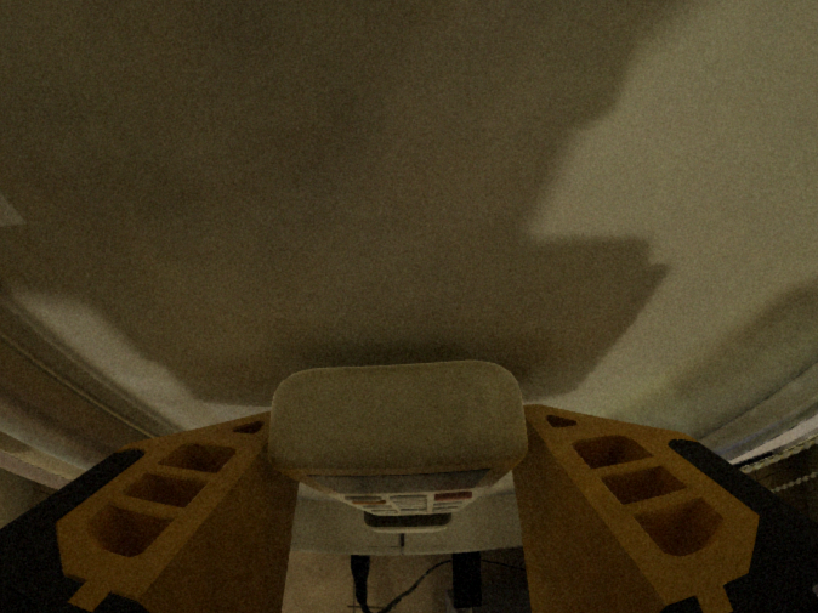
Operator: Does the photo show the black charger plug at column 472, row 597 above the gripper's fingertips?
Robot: No.
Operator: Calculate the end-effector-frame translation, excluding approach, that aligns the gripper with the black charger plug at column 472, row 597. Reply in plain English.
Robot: The move is 0.064 meters right and 0.278 meters down.
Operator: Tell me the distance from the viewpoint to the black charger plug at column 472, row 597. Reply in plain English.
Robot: It's 0.259 meters away.
